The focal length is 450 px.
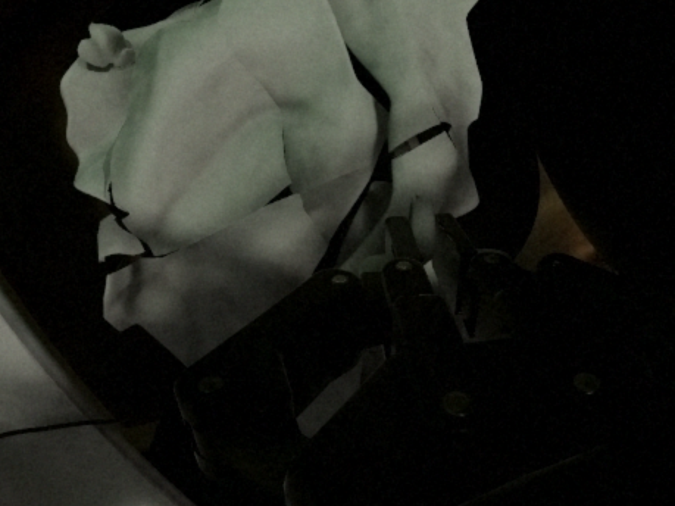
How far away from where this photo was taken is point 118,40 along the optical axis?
26.0cm

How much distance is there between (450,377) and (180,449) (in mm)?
968

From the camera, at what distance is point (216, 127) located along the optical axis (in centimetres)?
23.4

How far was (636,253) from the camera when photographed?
0.353m

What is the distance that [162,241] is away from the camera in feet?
0.740

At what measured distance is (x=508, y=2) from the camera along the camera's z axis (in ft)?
1.007

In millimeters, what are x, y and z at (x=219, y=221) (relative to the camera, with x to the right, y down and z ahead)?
(-60, -16, 226)

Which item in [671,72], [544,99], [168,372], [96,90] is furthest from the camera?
[168,372]

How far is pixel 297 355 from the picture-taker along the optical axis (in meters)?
0.102

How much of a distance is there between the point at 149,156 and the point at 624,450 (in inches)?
8.84

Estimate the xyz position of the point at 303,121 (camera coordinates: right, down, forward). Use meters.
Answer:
(-0.017, -0.068, 0.229)

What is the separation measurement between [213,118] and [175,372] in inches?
42.55

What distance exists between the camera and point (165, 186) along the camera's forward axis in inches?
8.67

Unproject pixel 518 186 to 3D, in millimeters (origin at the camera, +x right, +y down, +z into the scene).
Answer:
(213, -75, 500)

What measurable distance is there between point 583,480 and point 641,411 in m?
0.051

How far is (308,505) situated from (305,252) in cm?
17.2

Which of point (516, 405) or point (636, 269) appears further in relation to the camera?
point (636, 269)

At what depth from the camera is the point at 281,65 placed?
0.229 meters

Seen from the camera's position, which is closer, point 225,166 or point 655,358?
point 655,358

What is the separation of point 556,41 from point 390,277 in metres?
0.271

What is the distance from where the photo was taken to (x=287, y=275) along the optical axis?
0.755 ft

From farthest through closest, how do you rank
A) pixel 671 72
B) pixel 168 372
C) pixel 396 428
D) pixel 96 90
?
pixel 168 372, pixel 96 90, pixel 671 72, pixel 396 428

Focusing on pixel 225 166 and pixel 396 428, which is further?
pixel 225 166
